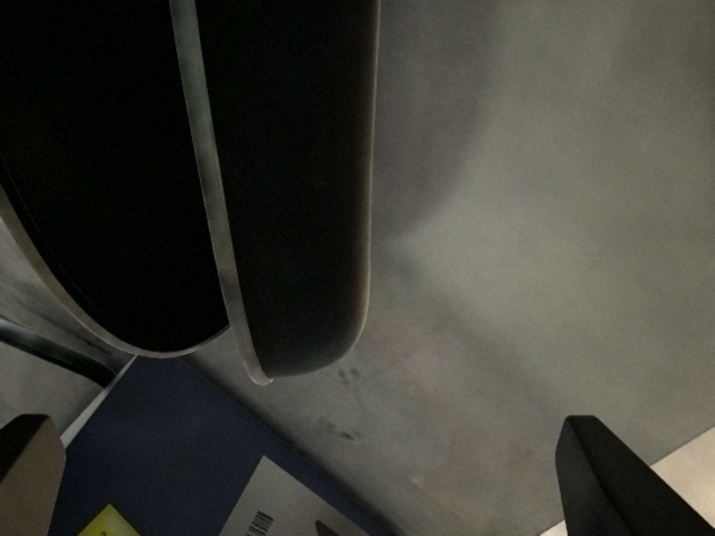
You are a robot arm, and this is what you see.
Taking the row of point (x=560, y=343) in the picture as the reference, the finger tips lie below it.
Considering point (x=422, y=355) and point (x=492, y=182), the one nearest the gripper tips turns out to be point (x=492, y=182).
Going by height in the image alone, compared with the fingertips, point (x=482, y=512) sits lower.
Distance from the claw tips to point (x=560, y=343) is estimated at 5 inches.
